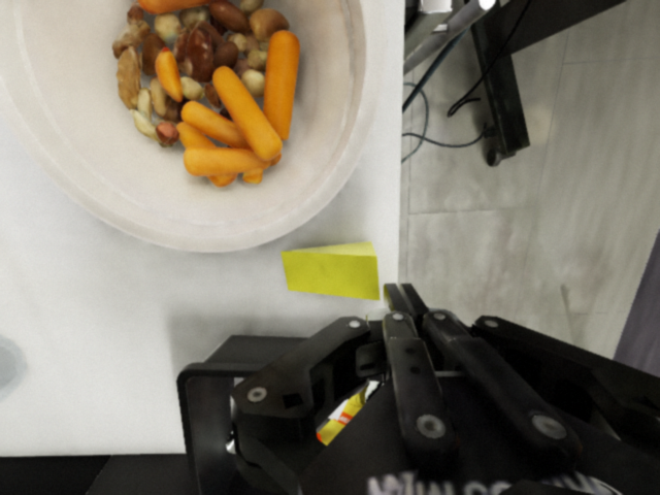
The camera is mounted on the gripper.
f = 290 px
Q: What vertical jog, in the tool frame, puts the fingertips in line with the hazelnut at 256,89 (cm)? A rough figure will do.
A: The gripper's vertical error to the hazelnut at 256,89, expressed in its own frame, is 11 cm up.
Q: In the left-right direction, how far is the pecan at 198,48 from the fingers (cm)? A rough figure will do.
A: For the pecan at 198,48: 10 cm to the left.
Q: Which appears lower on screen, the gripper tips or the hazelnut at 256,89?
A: In the photo, the gripper tips appear lower than the hazelnut at 256,89.
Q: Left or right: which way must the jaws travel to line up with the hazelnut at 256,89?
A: Left, no doubt.
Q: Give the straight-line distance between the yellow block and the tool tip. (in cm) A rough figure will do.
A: Estimated at 4 cm.
